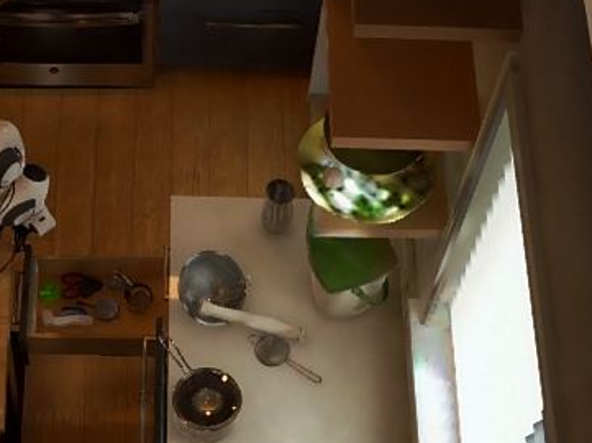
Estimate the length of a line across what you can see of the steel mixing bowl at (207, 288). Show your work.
Physical span ≈ 18.8 cm
Edges: (193, 318), (224, 254)
Span in the image = sqrt((224 - 193)^2 + (318 - 254)^2) = 71 px
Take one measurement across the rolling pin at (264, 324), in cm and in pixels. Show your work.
Physical span ≈ 29.3 cm
Edges: (200, 306), (308, 336)
Span in the image = sqrt((308 - 200)^2 + (336 - 306)^2) = 112 px
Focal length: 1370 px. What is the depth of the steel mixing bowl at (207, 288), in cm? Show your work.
Distance = focal length * physical span / span in the image = 1370 * 18.8 / 71 = 362.8 cm
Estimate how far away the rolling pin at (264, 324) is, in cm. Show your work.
Distance = focal length * physical span / span in the image = 1370 * 29.3 / 112 = 358.4 cm
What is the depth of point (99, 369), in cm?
454.2
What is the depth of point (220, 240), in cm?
373.3
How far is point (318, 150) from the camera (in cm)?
310.3
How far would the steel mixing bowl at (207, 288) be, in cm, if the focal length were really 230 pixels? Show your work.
Distance = focal length * physical span / span in the image = 230 * 18.8 / 71 = 60.9 cm
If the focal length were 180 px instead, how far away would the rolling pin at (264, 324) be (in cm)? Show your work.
Distance = focal length * physical span / span in the image = 180 * 29.3 / 112 = 47.1 cm
